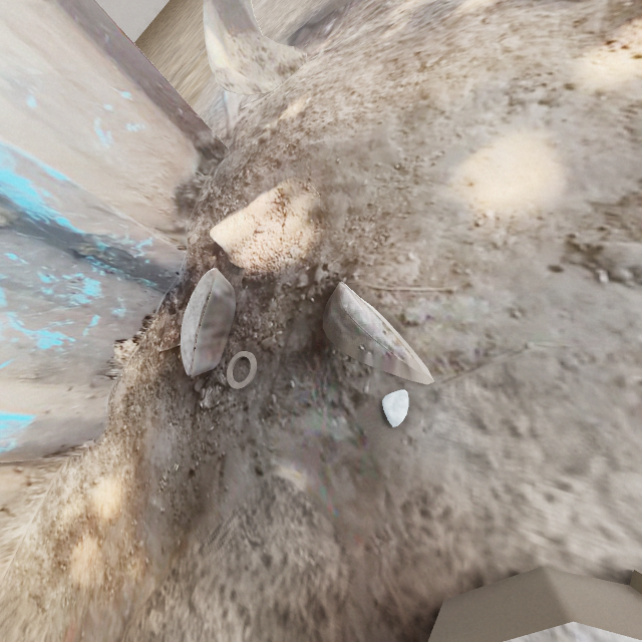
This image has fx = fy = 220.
1. Is it more than 500 millimetres from the camera to the grey pointed stone near (216,323)?
No
2. Hey, which is nearer the camera, the small white fragment near (391,405) or the tan speckled stone near (277,209)?
The small white fragment
3. Which one is less deep in the scene, the surface at (346,327) or the flat washer near (252,373)?
The surface at (346,327)
